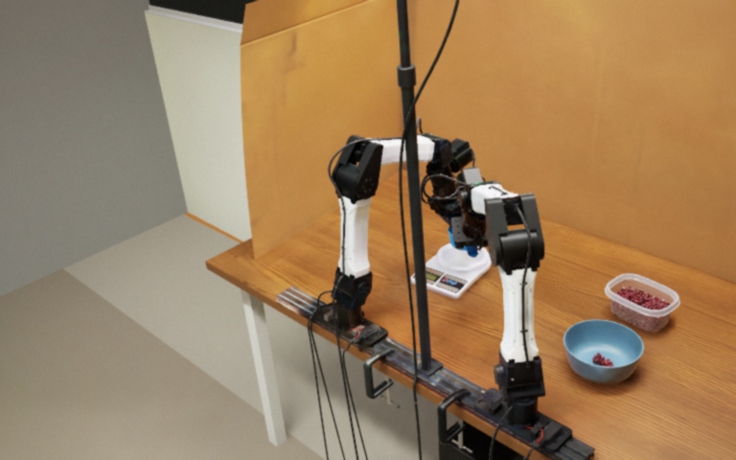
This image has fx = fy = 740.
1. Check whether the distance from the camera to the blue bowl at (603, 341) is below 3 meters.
yep
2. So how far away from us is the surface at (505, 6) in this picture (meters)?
about 2.06 meters
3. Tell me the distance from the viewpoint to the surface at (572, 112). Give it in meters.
about 2.04 meters
